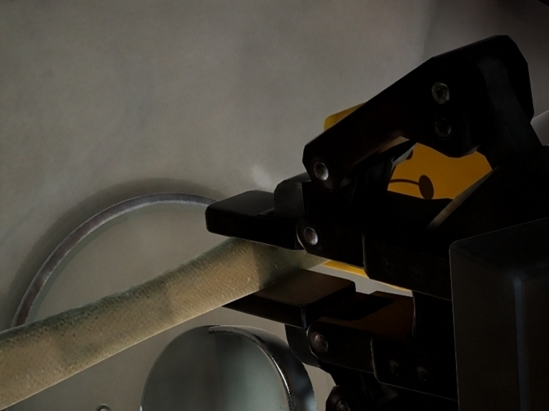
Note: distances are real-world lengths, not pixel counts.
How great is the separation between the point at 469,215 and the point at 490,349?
11.7 cm

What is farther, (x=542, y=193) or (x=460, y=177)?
(x=460, y=177)

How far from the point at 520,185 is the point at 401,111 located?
0.113 ft

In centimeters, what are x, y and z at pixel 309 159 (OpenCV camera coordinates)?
(0.9, -1.2, 40.9)

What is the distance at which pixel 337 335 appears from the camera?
0.420 metres

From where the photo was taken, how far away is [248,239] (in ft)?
1.437

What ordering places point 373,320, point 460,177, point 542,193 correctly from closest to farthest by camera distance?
point 542,193 < point 373,320 < point 460,177

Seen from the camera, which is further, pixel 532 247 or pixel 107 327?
pixel 107 327

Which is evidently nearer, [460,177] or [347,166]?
[347,166]

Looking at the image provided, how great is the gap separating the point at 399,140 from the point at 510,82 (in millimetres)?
31

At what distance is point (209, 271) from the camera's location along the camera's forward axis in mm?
428

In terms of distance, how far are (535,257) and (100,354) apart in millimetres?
160

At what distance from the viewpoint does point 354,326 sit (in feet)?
1.369

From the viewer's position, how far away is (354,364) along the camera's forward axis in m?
0.419

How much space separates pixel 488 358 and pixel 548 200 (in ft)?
0.334

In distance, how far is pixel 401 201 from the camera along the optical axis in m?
0.419

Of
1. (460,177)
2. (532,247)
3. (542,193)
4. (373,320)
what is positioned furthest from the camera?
(460,177)

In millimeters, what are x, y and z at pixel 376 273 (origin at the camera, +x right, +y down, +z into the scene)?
(25, 17, 398)

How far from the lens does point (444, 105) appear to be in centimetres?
37.3

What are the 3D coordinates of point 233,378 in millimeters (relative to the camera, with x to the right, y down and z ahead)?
(-15, 63, 589)

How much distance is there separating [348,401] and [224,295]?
4.3 centimetres

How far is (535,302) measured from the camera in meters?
0.258

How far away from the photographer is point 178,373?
572 millimetres
